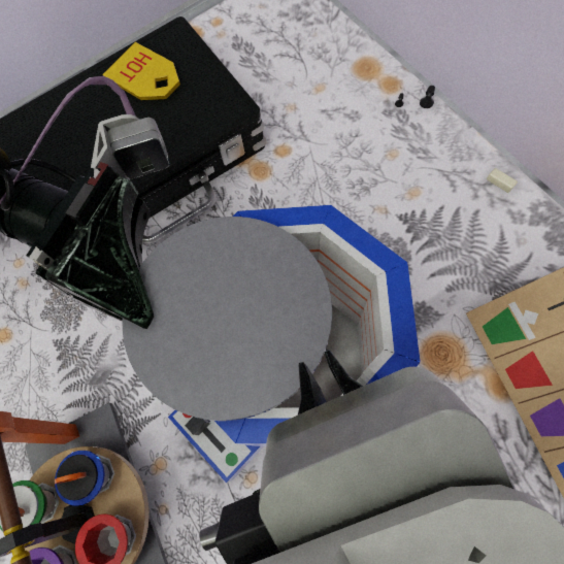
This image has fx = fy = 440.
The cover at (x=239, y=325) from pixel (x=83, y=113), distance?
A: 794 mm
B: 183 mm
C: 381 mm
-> C
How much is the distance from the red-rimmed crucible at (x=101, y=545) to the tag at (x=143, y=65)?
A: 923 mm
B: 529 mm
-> B
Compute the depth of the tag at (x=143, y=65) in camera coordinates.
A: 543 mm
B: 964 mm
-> A
